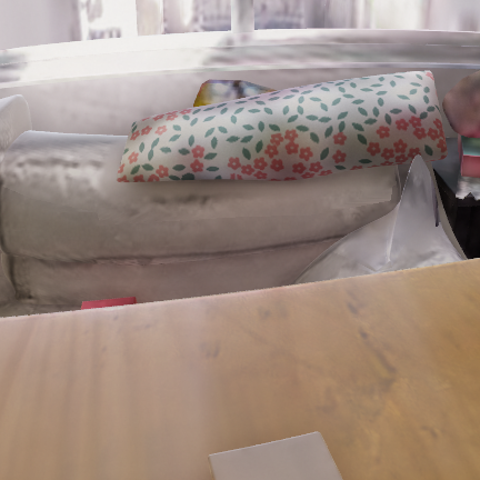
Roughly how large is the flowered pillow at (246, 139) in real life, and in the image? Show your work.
Real size ≈ 69.4 cm
Edges: (122, 157), (439, 113)
Size in the image = √((439 − 122)² + (157 − 113)²) = 320 px
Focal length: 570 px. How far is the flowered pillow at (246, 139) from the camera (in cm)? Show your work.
Distance = focal length × real size ÷ size in the image = 570 × 69.4 ÷ 320 = 123.6 cm
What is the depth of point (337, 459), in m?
0.144
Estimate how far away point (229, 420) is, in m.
0.156
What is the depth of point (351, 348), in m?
0.187
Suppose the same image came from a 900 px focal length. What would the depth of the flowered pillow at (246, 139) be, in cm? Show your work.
Distance = focal length × real size ÷ size in the image = 900 × 69.4 ÷ 320 = 195.2 cm
